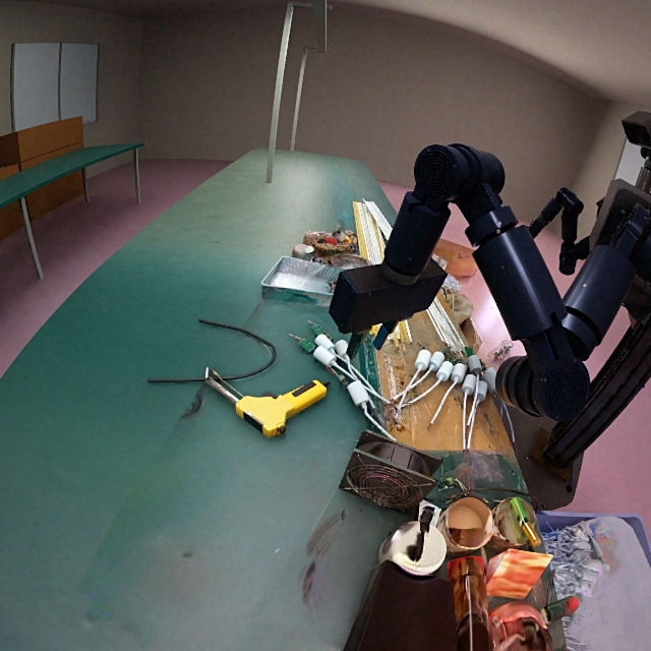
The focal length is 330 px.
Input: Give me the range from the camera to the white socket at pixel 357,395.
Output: ~0.587 m
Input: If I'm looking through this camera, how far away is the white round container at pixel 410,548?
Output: ~0.335 m
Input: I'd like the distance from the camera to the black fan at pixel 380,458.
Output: ~0.394 m
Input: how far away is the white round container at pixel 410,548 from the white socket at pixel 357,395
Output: ~0.297 m
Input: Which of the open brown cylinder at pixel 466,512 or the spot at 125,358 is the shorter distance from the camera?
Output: the open brown cylinder at pixel 466,512
